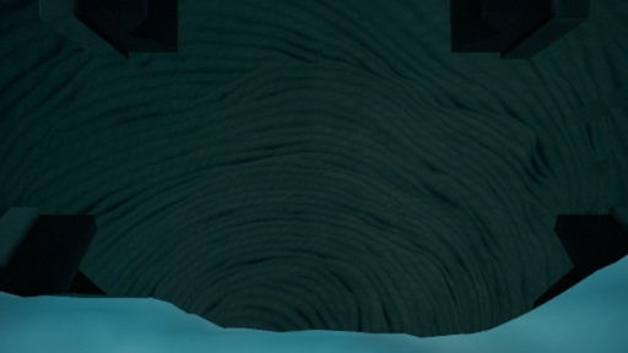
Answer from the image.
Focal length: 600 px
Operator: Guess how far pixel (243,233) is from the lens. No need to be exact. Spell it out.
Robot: eight inches
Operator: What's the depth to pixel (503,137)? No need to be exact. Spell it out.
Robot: six inches
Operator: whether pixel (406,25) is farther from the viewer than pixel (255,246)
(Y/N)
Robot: N
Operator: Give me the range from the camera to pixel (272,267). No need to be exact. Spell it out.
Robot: eight inches
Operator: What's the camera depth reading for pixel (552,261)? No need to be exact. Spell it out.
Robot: five inches
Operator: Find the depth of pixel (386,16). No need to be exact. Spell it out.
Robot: five inches
